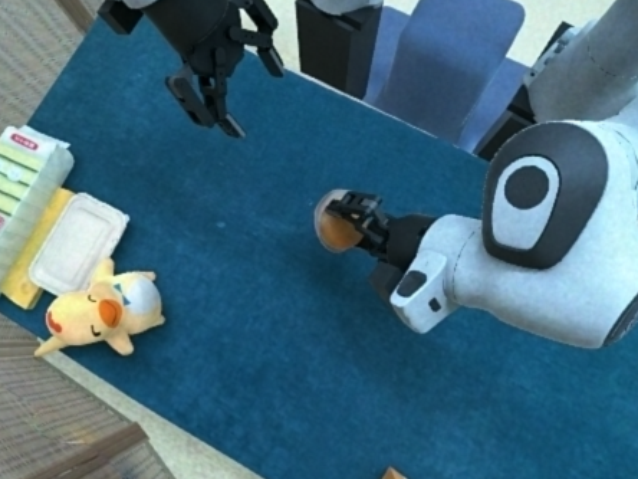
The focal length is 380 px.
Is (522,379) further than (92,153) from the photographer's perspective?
No

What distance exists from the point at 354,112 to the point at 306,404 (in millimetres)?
563

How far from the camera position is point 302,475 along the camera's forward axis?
0.611 m

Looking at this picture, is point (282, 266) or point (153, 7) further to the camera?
point (282, 266)

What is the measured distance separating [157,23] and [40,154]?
488 mm

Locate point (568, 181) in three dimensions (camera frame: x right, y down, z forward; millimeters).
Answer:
(173, -38, 279)

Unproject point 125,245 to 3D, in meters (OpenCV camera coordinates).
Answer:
(-0.376, 0.014, 0.713)

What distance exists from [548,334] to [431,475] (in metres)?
0.435

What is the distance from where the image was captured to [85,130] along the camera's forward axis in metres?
0.774

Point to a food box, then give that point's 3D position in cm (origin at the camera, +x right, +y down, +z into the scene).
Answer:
[63, 272], at (-47.3, 6.3, 67.0)

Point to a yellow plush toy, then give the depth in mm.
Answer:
(128, 302), 592 mm

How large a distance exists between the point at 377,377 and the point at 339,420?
0.327 ft

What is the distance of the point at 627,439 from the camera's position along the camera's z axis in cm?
62.9

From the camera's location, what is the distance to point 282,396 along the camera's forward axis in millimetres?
644

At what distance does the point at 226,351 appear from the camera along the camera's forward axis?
0.663m

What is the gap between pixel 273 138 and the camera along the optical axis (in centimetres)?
76.8

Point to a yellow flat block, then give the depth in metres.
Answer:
(17, 272), 0.684 metres

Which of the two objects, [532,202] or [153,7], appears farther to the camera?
[153,7]

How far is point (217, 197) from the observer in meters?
0.737

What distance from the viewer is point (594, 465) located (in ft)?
2.029
